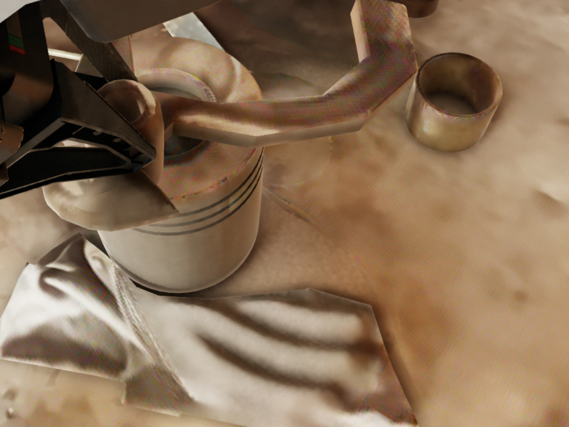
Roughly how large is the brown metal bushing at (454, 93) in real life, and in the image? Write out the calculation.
Real span: about 7.3 cm
Endpoints: (427, 147), (473, 56)
Apparent span = sqrt((473 - 427)^2 + (147 - 56)^2) = 102 px
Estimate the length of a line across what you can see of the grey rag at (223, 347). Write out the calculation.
Real span: about 25.3 cm
Endpoints: (10, 296), (403, 391)
Apparent span = sqrt((403 - 10)^2 + (391 - 296)^2) = 404 px
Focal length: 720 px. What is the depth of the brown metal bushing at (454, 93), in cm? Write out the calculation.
Depth = focal length * real span / apparent span = 720 * 7.3 / 102 = 51.5 cm
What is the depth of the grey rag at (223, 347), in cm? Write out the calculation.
Depth = focal length * real span / apparent span = 720 * 25.3 / 404 = 45.1 cm
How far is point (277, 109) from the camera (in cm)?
31.2
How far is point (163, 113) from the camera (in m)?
0.31
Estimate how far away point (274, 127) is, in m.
0.31
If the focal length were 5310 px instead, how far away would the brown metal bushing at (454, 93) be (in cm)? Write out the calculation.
Depth = focal length * real span / apparent span = 5310 * 7.3 / 102 = 380.0 cm
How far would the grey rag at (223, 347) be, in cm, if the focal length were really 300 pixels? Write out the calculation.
Depth = focal length * real span / apparent span = 300 * 25.3 / 404 = 18.8 cm
